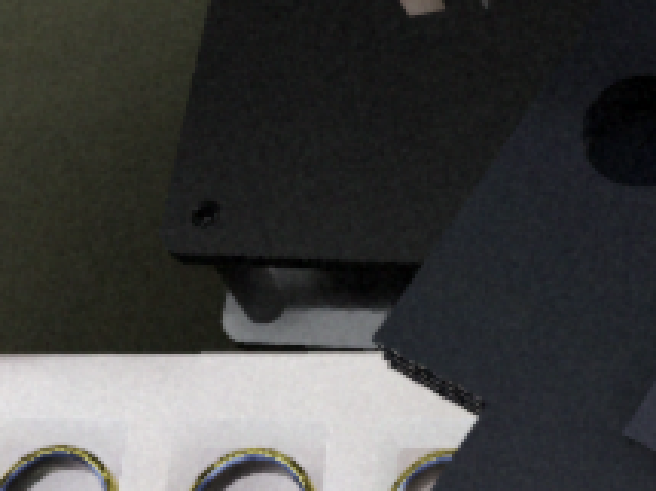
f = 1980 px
A string stretched from the surface at (300,434) to the surface at (630,269) would measure 12.3 centimeters.
Comparing how far the surface at (202,150) and the surface at (511,199) are from the camera, the nearer is the surface at (511,199).
The nearer to the camera, of the surface at (630,269) and the surface at (236,160), is the surface at (630,269).
Comparing the surface at (25,309) with the surface at (651,68), the nearer to the camera is the surface at (651,68).
From the surface at (511,199) to the surface at (236,160) it is 60.6 centimeters.
The estimated depth of the surface at (300,434) from the camera is 33.8 centimeters.
The Euclidean distance from the surface at (202,150) to the surface at (651,68) measures 61.2 centimeters.
